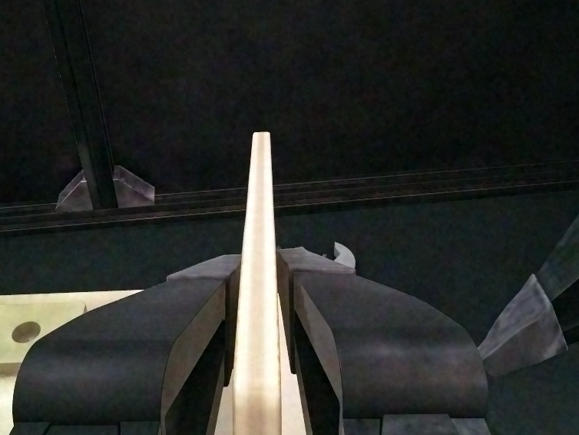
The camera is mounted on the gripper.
Point (x=243, y=334) appears at a camera distance of 9 cm.
Judging by eye, point (x=468, y=87) is 46 cm from the camera.
Point (x=138, y=202) is at a depth of 45 cm.
The distance from the camera to point (x=491, y=365) comes out to 18 cm.
The z-distance from the camera to point (x=282, y=198) is 47 cm.
The photo places point (x=269, y=23) at a depth of 40 cm.
The z-distance from the camera to point (x=447, y=393) is 8 cm.
